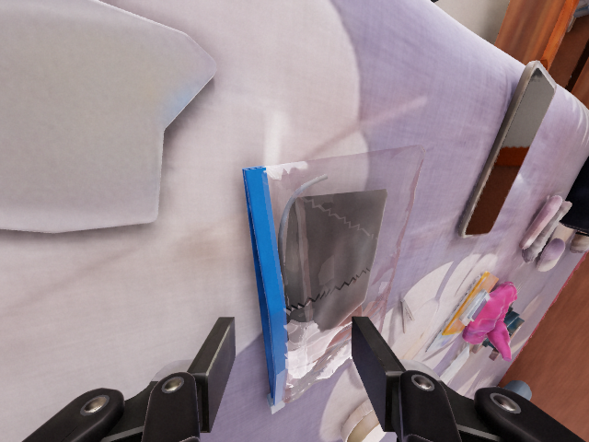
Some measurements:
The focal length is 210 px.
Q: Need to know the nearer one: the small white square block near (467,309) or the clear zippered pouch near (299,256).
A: the clear zippered pouch
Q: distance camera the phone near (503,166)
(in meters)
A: roughly 0.226 m
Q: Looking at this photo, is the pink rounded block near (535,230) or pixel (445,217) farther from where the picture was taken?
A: the pink rounded block near (535,230)
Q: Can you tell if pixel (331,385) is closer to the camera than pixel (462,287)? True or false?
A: true
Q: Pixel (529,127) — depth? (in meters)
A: roughly 0.227 m
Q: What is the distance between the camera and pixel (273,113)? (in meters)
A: roughly 0.096 m
